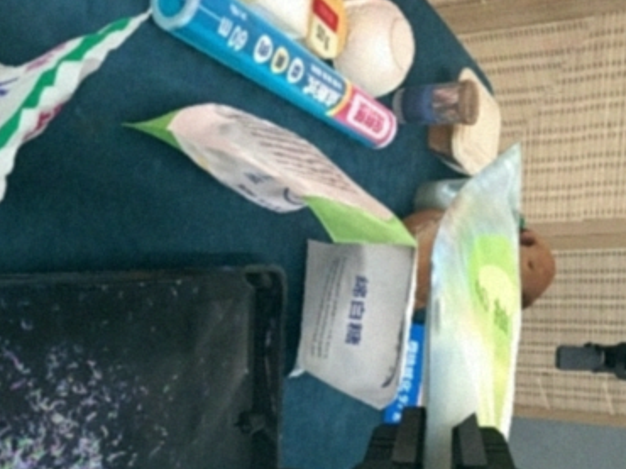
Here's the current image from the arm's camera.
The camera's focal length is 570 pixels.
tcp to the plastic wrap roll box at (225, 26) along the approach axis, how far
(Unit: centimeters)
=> Looking down the gripper's axis, the fingertips are behind the plastic wrap roll box at (225, 26) by 27.5 cm.
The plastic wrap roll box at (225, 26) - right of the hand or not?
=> Nope.
